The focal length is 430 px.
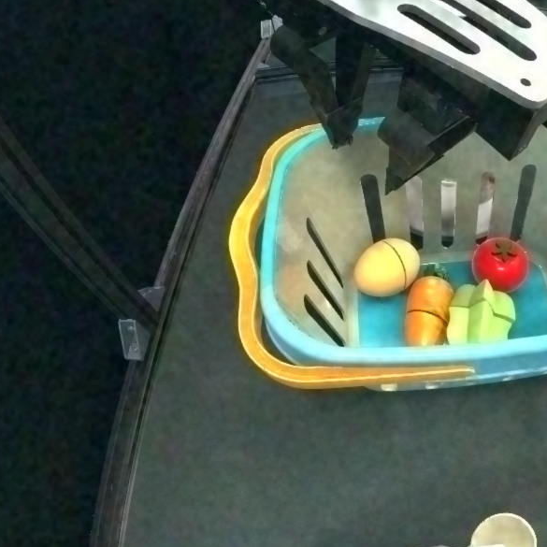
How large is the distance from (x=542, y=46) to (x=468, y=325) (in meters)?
0.201

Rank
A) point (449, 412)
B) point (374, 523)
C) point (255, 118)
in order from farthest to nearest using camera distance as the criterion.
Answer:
1. point (255, 118)
2. point (449, 412)
3. point (374, 523)

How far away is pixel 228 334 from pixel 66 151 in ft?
0.651

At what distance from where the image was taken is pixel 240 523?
26.4cm

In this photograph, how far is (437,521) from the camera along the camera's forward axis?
0.752 ft

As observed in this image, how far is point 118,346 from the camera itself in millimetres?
349

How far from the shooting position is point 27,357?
247 mm

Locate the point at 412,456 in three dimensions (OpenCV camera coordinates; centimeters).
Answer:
(9.2, 12.5, 26.0)

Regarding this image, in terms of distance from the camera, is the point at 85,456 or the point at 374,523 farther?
the point at 85,456

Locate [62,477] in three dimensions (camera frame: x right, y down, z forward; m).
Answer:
(-0.158, 0.143, 0.260)

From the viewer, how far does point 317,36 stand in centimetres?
16.6

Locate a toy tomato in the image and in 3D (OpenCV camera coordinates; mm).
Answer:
(511, 262), at (176, -10, 281)

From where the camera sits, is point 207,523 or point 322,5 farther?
point 207,523

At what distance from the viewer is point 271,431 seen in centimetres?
29.9

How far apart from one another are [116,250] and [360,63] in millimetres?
250

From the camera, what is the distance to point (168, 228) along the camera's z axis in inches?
17.35

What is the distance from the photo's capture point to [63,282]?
0.286 m

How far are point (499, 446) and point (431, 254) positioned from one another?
6.67 inches
